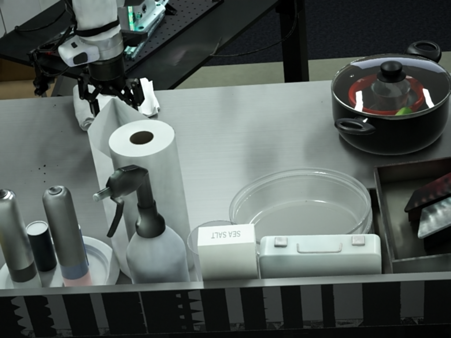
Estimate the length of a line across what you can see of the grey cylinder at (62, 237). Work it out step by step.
Real size ≈ 4.9 cm
Endpoints: (52, 240), (80, 233)
Size in pixels = √((80 − 52)² + (240 − 233)²) = 29 px
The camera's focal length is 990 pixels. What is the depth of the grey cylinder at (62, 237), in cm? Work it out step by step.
Distance from the camera = focal length × real size / size in pixels = 990 × 4.9 / 29 = 167.3 cm
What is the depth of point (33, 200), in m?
2.038
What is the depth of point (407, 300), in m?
1.639
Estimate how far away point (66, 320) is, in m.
1.709
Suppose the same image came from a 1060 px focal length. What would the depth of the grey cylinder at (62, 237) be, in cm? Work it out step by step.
Distance from the camera = focal length × real size / size in pixels = 1060 × 4.9 / 29 = 179.1 cm
